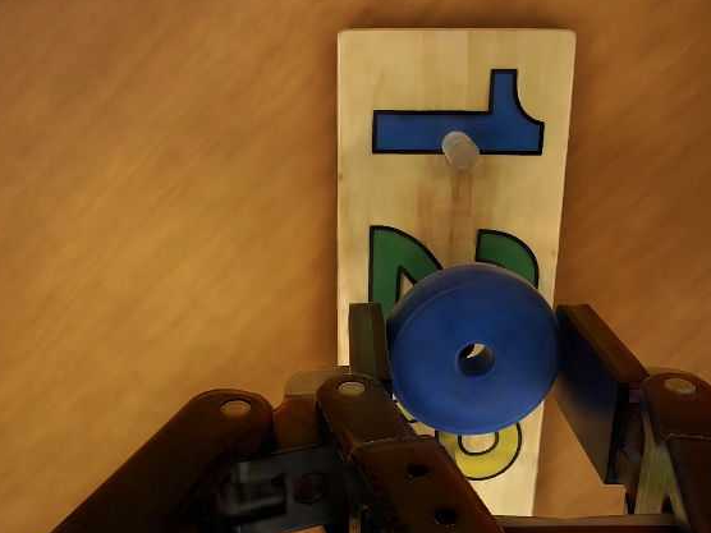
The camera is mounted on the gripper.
- Quick one: depth of the surface at (372, 170)?
- 0.177 m
- Looking at this photo, what's the depth of the surface at (707, 482)?
- 0.093 m
- How much more remote from the camera is the surface at (628, 67) than the surface at (344, 519)?
- 0.055 m
- does the camera sit more than 0.08 m from the surface at (225, 198)
Yes or no?
- Yes
- Q: distance between the surface at (372, 170) and the surface at (345, 240)?
- 0.018 m
- Quick one: depth of the surface at (345, 240)?
- 0.183 m
